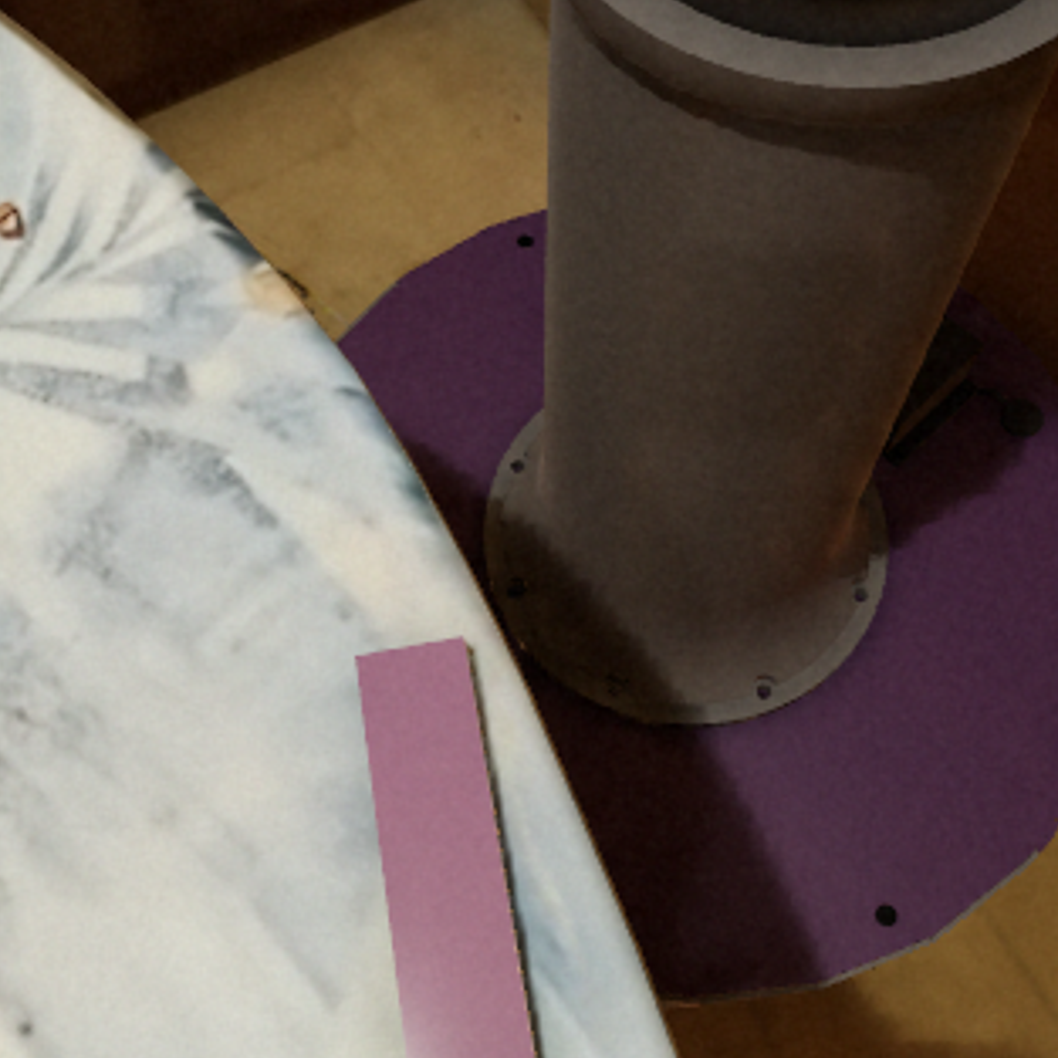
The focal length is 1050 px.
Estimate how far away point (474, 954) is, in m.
0.169
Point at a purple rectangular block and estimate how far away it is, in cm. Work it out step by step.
Position in the image: (458, 975)
Edges: (396, 982), (520, 961)
Apparent size = √((520 - 396)² + (982 - 961)²) = 126 px
Real size ≈ 2.0 cm
Distance from the camera = focal length × real size / apparent size = 1050 × 2.0 / 126 = 16.7 cm
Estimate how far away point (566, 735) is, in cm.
62.5
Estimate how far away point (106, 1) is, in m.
1.081
